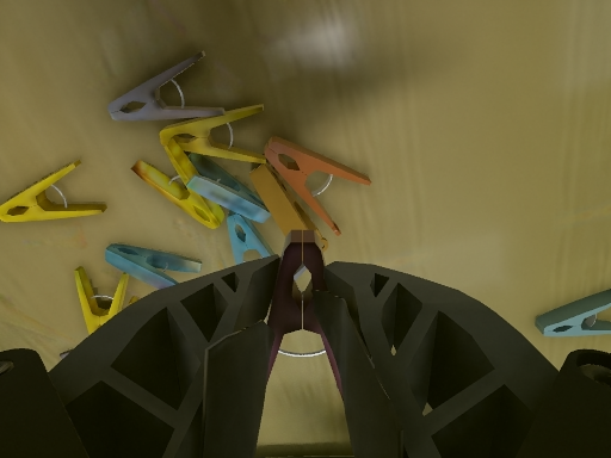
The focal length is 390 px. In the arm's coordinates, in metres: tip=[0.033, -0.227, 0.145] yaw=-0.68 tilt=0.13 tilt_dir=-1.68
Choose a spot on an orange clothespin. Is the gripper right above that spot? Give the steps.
Orange clothespin: pixel (300, 172)
Where the gripper would land: (287, 154)
Offset right in the picture ≈ 0.006 m
Offset up in the picture ≈ -0.011 m
Picture right, in the arm's axes = (cos(yaw), sin(yaw)) = (cos(-0.68), sin(-0.68)) = (0.778, -0.629)
Picture up, in the arm's axes = (-sin(yaw), cos(yaw)) = (0.629, 0.778)
Move = offset right · picture right + offset up · picture up = 0.006 · (0.778, -0.629) + (-0.011) · (0.629, 0.778) = (-0.002, -0.012) m
New position = tip + move = (0.033, -0.227) + (-0.002, -0.012) = (0.031, -0.239) m
Length of the move = √((-0.002)² + (-0.012)²) = 0.012 m
Lined up (within 0.02 m)? 0.012 < 0.02, so yes
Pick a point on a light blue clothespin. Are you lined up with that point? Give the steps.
Light blue clothespin: pixel (236, 199)
Where the gripper would land: (287, 154)
Offset right in the picture ≈ -0.028 m
Offset up in the picture ≈ -0.023 m
Picture right, in the arm's axes = (cos(yaw), sin(yaw)) = (cos(-0.68), sin(-0.68)) = (0.778, -0.629)
Picture up, in the arm's axes = (-sin(yaw), cos(yaw)) = (0.629, 0.778)
Move = offset right · picture right + offset up · picture up = -0.028 · (0.778, -0.629) + (-0.023) · (0.629, 0.778) = (-0.036, 0.000) m
New position = tip + move = (0.033, -0.227) + (-0.036, 0.000) = (-0.003, -0.227) m
Length of the move = √((-0.036)² + 0.000²) = 0.036 m
Lined up (within 0.02 m)? 0.036 ≥ 0.02, so no
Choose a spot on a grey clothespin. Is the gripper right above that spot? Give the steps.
Grey clothespin: pixel (148, 88)
Where the gripper would land: (287, 154)
Offset right in the picture ≈ -0.067 m
Offset up in the picture ≈ 0.033 m
Picture right, in the arm's axes = (cos(yaw), sin(yaw)) = (cos(-0.68), sin(-0.68)) = (0.778, -0.629)
Picture up, in the arm's axes = (-sin(yaw), cos(yaw)) = (0.629, 0.778)
Move = offset right · picture right + offset up · picture up = -0.067 · (0.778, -0.629) + 0.033 · (0.629, 0.778) = (-0.031, 0.068) m
New position = tip + move = (0.033, -0.227) + (-0.031, 0.068) = (0.002, -0.159) m
Length of the move = √((-0.031)² + 0.068²) = 0.075 m
Lined up (within 0.02 m)? 0.075 ≥ 0.02, so no
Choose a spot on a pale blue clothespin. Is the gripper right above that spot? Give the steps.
Pale blue clothespin: pixel (574, 311)
Where the gripper would land: (287, 154)
Offset right in the picture ≈ 0.205 m
Offset up in the picture ≈ -0.125 m
Picture right, in the arm's axes = (cos(yaw), sin(yaw)) = (cos(-0.68), sin(-0.68)) = (0.778, -0.629)
Picture up, in the arm's axes = (-sin(yaw), cos(yaw)) = (0.629, 0.778)
Move = offset right · picture right + offset up · picture up = 0.205 · (0.778, -0.629) + (-0.125) · (0.629, 0.778) = (0.081, -0.226) m
New position = tip + move = (0.033, -0.227) + (0.081, -0.226) = (0.114, -0.453) m
Length of the move = √(0.081² + (-0.226)²) = 0.240 m
Lined up (within 0.02 m)? 0.240 ≥ 0.02, so no
